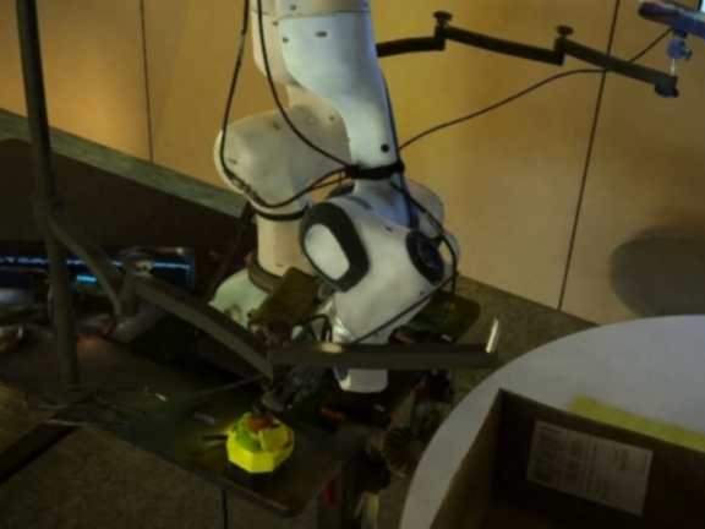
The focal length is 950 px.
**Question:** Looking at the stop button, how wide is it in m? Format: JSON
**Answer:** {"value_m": 0.08}

